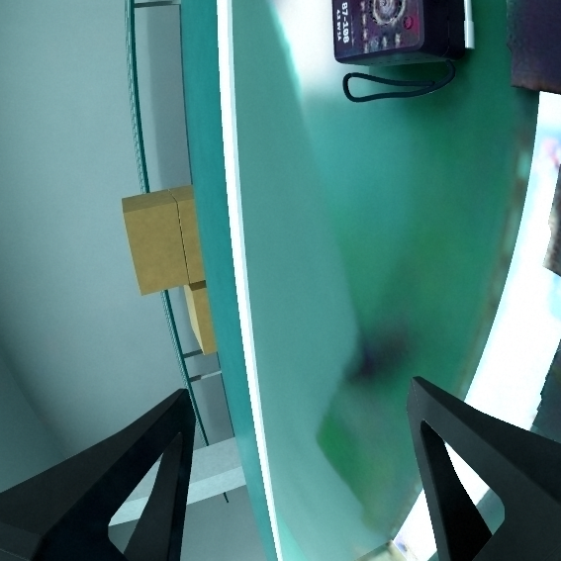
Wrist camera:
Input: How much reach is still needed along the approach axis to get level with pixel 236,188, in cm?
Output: ~43.1cm
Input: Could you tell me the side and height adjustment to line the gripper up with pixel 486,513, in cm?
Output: Right: 13.1cm / down: 14.1cm
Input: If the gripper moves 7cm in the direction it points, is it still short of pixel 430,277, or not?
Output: Yes
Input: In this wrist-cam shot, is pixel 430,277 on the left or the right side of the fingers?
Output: Right
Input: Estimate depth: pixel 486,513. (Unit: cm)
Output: ~19.0cm
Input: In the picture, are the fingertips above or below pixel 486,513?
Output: Above
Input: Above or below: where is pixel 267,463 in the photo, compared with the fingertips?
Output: Below
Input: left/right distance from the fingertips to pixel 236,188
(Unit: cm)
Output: Left: 7.5cm
